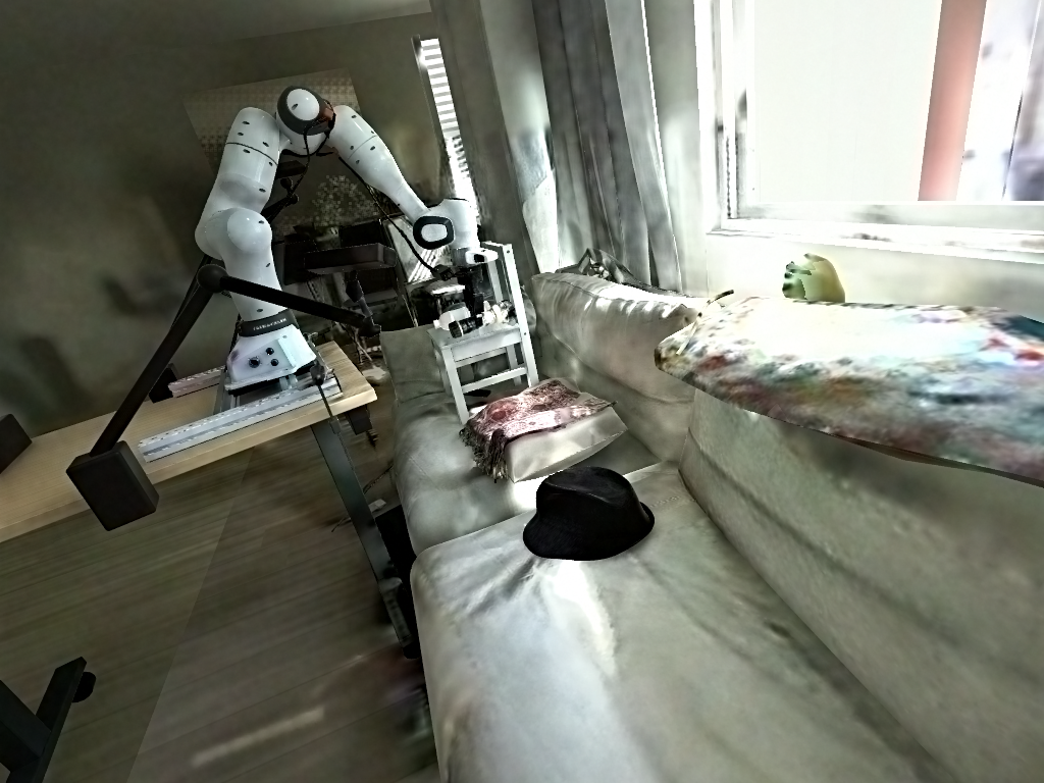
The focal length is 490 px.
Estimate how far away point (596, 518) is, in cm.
96.1
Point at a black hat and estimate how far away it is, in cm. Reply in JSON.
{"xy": [590, 522], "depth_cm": 97.2}
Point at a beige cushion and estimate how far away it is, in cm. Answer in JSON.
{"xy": [563, 451], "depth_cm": 117.0}
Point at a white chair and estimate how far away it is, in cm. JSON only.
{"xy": [476, 348], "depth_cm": 151.8}
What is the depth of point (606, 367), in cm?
138.9
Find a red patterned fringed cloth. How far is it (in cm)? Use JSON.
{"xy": [535, 418], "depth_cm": 120.0}
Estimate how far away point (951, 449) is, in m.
0.462
